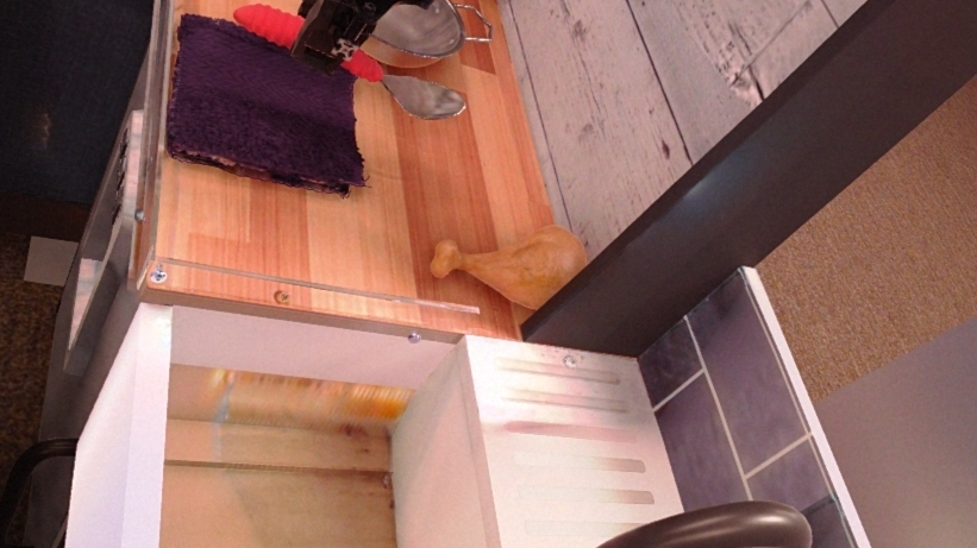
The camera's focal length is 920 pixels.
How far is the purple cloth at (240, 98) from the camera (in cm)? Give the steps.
Actual size ≈ 10.6 cm
Opposite edges: (172, 84), (355, 124)
Size in the image = sqrt((355 - 172)^2 + (124 - 84)^2) = 187 px
Distance = focal length * actual size / size in the image = 920 * 10.6 / 187 = 52.1 cm
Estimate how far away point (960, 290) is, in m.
2.11
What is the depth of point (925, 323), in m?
1.92
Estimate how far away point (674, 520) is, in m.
0.32
